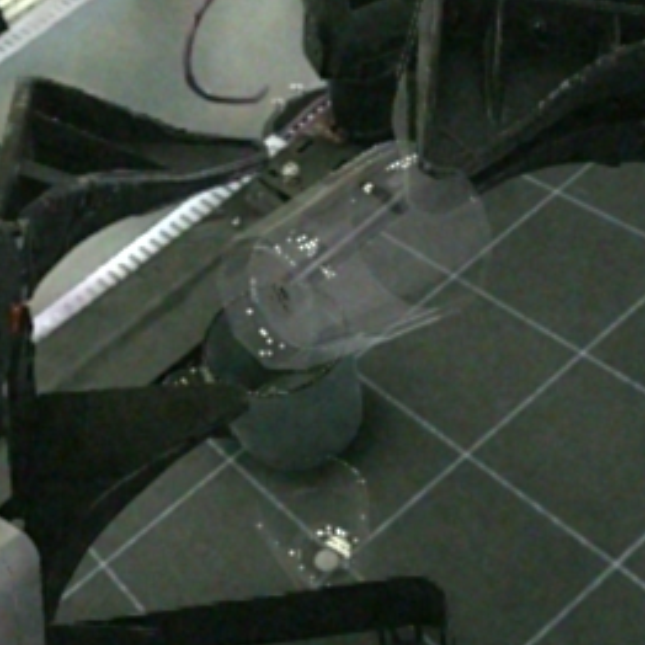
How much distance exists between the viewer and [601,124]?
0.400m

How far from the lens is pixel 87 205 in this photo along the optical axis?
274 mm

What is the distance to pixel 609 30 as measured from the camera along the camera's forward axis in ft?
1.265

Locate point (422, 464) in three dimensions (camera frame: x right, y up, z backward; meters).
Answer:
(0.060, -0.089, -0.666)

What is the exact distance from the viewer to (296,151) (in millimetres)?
838

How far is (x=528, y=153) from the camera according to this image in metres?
0.379

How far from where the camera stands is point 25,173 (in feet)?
0.868

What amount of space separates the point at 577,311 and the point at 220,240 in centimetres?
27.0

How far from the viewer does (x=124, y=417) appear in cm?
36.8

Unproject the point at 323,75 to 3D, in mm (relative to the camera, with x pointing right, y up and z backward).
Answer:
(-3, 177, -779)

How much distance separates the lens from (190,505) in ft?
2.196

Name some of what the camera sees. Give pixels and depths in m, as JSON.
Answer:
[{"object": "clear cup", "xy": [345, 272], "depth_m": 0.323}]
